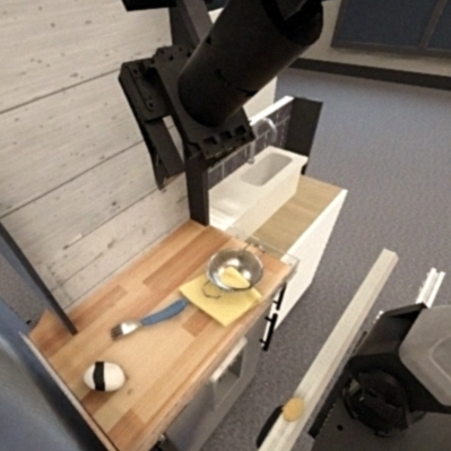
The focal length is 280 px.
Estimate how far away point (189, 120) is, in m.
0.25
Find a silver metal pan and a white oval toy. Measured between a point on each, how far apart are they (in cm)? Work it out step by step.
Silver metal pan: pixel (234, 259), depth ≈ 51.4 cm
White oval toy: pixel (105, 381), depth ≈ 37.5 cm
Offset across the image ≈ 25.4 cm
Depth offset = 51.4 - 37.5 = 13.9 cm
Distance = √(offset across the image² + depth offset²) = √(25.4² + 13.9²) = 29.0 cm
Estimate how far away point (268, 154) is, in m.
0.79
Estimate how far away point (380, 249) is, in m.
1.32
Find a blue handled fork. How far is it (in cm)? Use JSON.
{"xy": [130, 327], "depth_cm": 44.6}
